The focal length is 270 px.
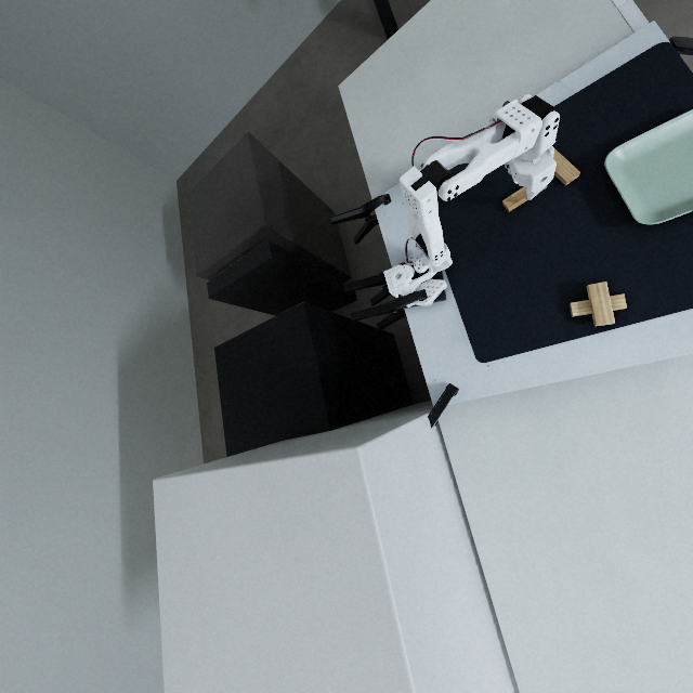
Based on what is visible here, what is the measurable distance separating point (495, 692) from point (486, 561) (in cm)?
15.0

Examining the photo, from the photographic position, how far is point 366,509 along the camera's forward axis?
273mm

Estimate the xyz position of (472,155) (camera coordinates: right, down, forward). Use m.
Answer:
(0.156, -0.236, 0.334)

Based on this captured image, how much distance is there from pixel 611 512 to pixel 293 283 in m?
1.12

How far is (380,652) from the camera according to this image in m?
0.25

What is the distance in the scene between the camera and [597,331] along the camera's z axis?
16.61 inches

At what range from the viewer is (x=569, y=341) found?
1.444 feet

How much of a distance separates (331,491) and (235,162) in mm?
1316

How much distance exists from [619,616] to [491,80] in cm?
94.4

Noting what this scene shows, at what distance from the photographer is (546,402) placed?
17.86 inches

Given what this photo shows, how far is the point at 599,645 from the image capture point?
1.301 feet

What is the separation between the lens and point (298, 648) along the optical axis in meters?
0.30

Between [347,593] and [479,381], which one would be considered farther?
[479,381]

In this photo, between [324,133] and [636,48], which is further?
[324,133]

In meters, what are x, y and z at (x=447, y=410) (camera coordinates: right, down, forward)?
(0.199, 0.127, 0.531)

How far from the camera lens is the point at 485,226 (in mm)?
518

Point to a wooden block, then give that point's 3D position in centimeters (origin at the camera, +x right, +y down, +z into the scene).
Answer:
(597, 297), at (38.0, -7.5, 41.0)

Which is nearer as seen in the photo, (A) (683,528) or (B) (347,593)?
(B) (347,593)
